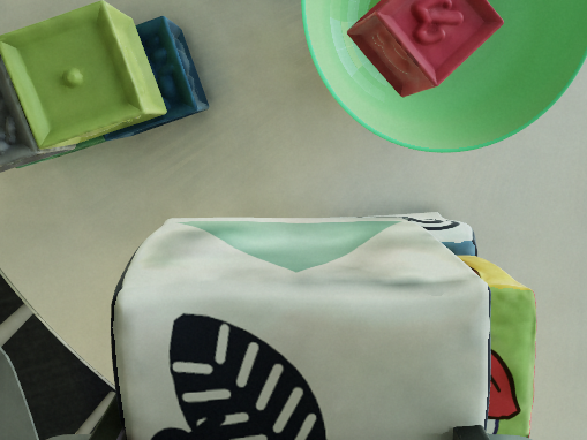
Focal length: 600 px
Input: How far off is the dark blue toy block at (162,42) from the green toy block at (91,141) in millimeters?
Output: 67
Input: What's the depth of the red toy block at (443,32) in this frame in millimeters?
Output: 327
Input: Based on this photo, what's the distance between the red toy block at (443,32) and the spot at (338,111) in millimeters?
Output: 88
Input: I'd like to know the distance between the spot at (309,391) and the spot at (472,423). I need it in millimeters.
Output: 35
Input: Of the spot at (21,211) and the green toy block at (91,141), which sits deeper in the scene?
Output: spot at (21,211)
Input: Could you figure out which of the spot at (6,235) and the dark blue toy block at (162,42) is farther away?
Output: spot at (6,235)
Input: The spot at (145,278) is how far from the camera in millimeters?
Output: 125
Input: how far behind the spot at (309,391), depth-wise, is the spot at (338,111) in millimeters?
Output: 269
